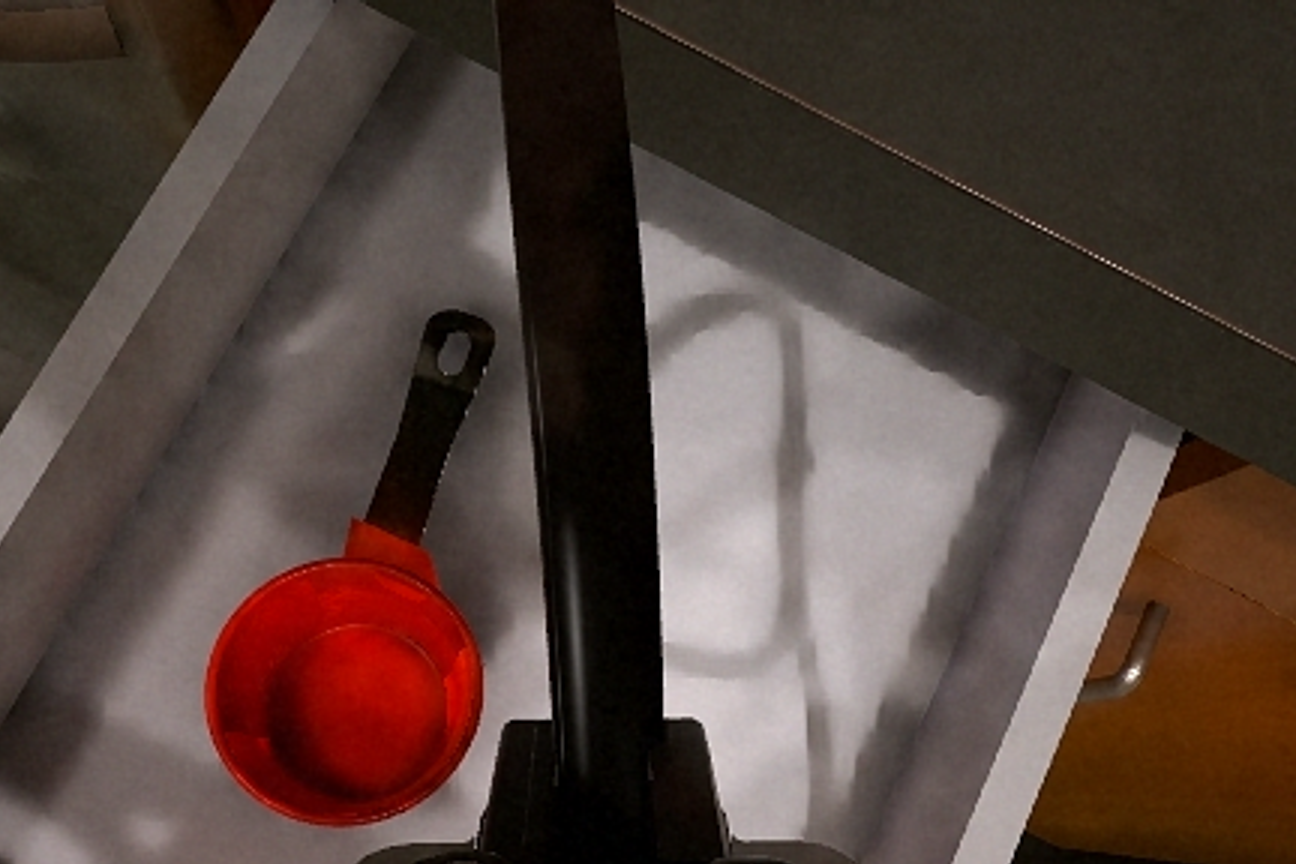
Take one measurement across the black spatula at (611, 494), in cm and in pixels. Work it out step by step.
Real span ≈ 1.3 cm
Opposite edges: (537, 499), (656, 491)
Span in pixels = √((656 − 537)² + (499 − 491)²) = 119 px
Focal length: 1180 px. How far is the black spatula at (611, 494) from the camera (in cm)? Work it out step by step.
Distance from the camera = focal length × real span / span in pixels = 1180 × 1.3 / 119 = 12.9 cm
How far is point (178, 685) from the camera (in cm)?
30.4
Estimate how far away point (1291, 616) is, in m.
0.38
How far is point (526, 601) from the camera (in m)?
0.32
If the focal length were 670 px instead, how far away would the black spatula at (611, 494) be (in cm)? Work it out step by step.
Distance from the camera = focal length × real span / span in pixels = 670 × 1.3 / 119 = 7.3 cm
